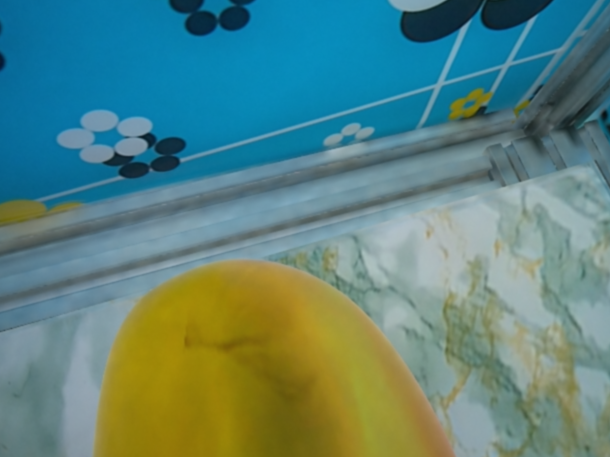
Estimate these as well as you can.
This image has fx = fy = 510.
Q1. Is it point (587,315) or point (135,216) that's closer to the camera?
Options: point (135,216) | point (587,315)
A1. point (587,315)

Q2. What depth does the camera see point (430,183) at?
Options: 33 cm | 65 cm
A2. 33 cm

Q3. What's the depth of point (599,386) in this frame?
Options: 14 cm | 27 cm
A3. 27 cm

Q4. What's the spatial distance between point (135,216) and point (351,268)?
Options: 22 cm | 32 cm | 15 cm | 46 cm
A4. 15 cm

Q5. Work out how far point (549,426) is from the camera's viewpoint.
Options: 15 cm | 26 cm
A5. 26 cm

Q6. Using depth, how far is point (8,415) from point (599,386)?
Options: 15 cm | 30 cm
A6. 30 cm

